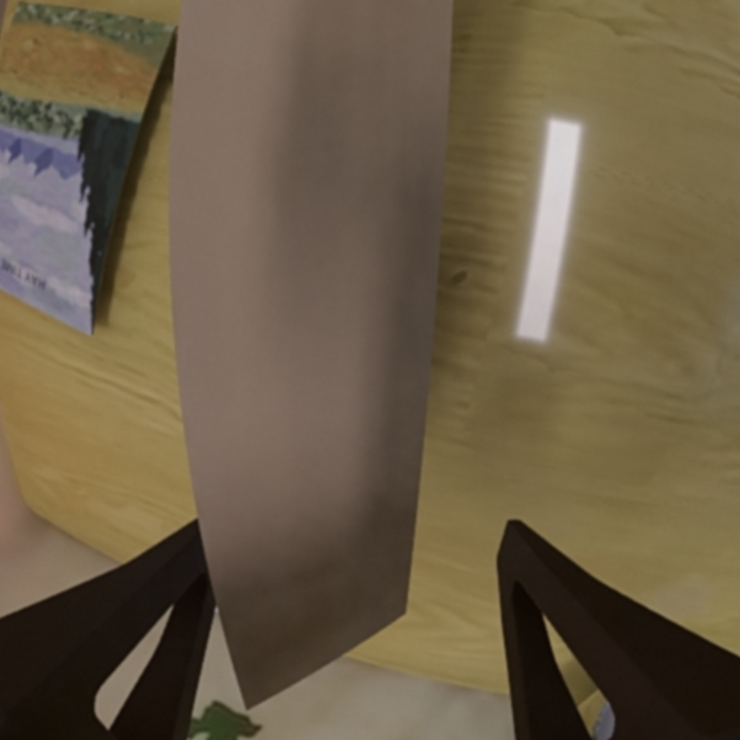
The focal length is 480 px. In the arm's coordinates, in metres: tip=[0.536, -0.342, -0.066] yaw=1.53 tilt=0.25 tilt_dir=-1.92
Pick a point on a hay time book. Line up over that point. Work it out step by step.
Hay time book: pixel (50, 168)
Where the gripper would land: (365, 529)
Offset right in the image ≈ -0.210 m
Offset up in the image ≈ 0.097 m
Image right, in the arm's axes = (cos(yaw), sin(yaw)) = (cos(1.53), sin(1.53)) = (0.041, 0.999)
Image up, in the arm's axes = (-sin(yaw), cos(yaw)) = (-0.999, 0.041)
Move = offset right × image right + offset up × image up = -0.210 × (0.041, 0.999) + 0.097 × (-0.999, 0.041) = (-0.106, -0.206) m
New position = tip + move = (0.536, -0.342) + (-0.106, -0.206) = (0.430, -0.548) m
Distance to move = √((-0.106)² + (-0.206)²) = 0.232 m
Lined up before the move (within 0.02 m)? 0.232 ≥ 0.02, so no
